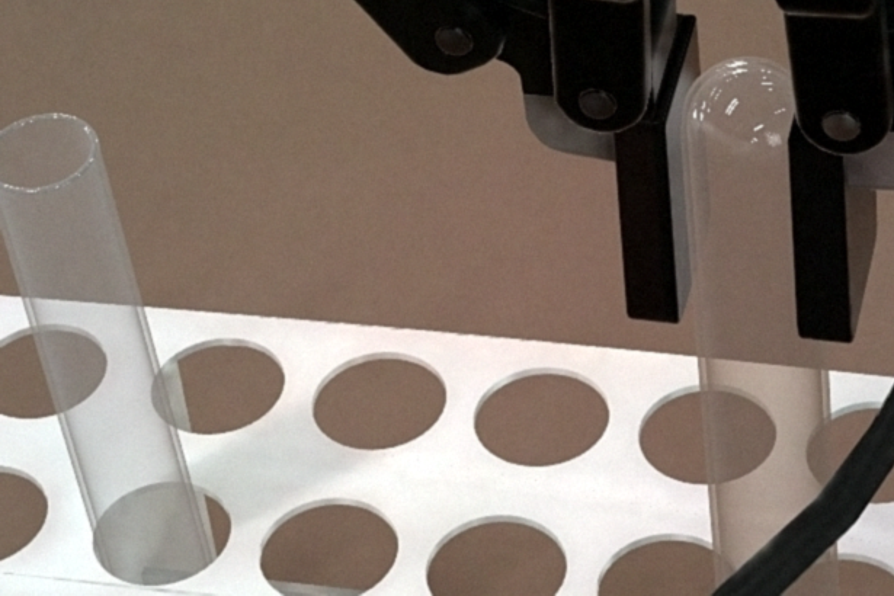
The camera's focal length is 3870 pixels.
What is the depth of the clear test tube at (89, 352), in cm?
62.2
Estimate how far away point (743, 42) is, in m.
0.87
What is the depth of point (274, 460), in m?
0.65
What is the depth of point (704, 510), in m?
0.64
